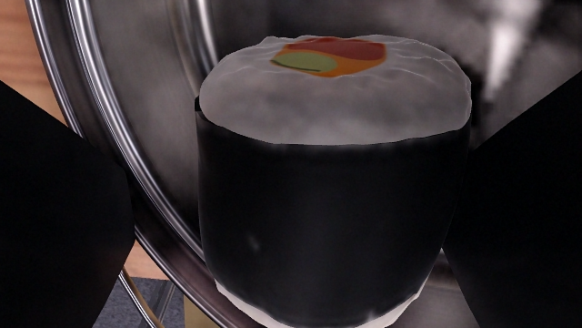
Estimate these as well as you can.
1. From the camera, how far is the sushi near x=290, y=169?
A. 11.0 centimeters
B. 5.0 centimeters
B
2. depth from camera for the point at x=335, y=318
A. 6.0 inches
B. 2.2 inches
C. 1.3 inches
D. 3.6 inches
B
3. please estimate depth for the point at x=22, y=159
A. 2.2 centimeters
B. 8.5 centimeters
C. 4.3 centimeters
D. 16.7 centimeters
C
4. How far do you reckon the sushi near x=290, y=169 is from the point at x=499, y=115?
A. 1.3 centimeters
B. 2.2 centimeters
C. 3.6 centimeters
C
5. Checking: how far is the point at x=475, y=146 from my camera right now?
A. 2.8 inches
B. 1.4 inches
A
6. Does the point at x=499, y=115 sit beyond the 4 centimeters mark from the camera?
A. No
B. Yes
B
